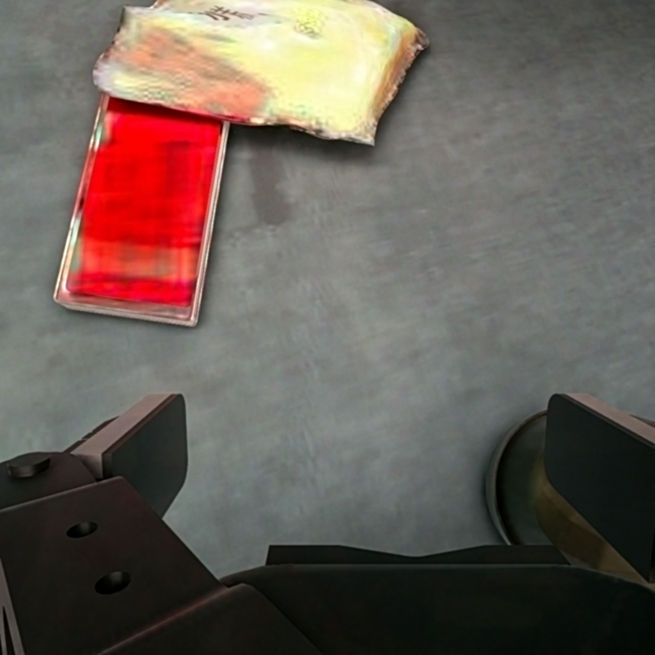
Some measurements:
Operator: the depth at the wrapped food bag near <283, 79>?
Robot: 25.7 centimeters
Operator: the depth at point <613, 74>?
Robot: 30.0 centimeters
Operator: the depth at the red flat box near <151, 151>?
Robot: 26.5 centimeters
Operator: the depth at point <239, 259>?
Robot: 26.6 centimeters
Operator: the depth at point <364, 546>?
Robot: 23.1 centimeters
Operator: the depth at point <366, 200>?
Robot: 27.6 centimeters
